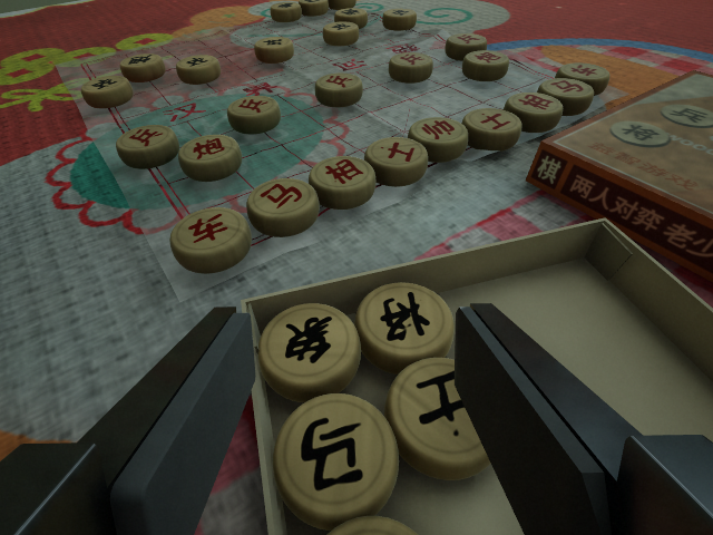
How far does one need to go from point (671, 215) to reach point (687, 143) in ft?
0.158

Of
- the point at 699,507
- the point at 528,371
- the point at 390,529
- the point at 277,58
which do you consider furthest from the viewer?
the point at 277,58

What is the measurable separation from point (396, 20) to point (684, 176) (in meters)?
0.263

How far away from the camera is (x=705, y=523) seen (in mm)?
27

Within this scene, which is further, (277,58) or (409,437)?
(277,58)

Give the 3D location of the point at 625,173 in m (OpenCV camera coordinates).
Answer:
(0.100, -0.035, 0.154)

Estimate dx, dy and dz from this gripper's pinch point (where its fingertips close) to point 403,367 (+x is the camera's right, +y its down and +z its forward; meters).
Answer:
(0.013, 0.012, 0.031)

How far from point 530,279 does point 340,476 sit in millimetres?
93

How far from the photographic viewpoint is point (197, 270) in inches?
5.55

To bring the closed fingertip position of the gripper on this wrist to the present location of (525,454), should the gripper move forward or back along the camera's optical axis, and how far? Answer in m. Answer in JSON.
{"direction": "back", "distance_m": 0.030}

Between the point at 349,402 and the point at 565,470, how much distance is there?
0.064 meters

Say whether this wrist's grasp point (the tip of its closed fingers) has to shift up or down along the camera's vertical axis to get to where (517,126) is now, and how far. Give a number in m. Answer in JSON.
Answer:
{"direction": "up", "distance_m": 0.081}

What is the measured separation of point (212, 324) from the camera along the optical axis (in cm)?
6.8

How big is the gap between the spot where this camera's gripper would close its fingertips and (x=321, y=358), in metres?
0.031

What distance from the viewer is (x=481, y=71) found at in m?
0.255

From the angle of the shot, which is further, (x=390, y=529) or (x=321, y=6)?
(x=321, y=6)

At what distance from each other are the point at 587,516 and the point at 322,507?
0.195ft

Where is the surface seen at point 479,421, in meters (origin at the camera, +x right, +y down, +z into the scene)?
(0.019, 0.024, 0.064)

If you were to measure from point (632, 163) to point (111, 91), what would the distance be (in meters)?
0.274

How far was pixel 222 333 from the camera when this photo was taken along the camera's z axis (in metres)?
0.066

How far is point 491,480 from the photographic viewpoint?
0.096m

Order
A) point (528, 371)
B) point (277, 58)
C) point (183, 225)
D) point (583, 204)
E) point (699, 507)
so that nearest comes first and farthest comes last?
point (699, 507)
point (528, 371)
point (183, 225)
point (583, 204)
point (277, 58)

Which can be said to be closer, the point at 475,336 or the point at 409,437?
the point at 475,336

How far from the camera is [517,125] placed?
0.196 m

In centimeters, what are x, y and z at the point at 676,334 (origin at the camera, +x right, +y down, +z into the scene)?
(9.2, 2.0, 12.0)

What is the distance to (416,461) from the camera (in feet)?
0.300

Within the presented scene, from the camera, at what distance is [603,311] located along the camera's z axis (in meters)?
0.131
